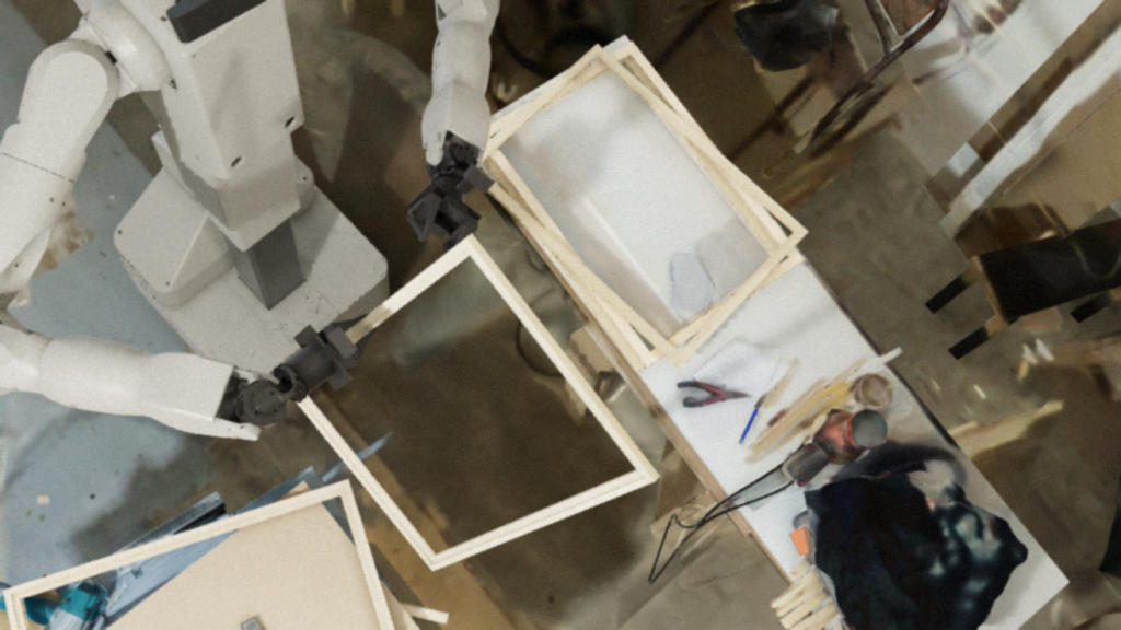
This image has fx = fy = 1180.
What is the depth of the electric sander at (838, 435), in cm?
229.6
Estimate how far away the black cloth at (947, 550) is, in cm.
227.7
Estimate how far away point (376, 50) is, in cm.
353.3
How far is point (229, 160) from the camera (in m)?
2.038
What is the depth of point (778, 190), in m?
3.540
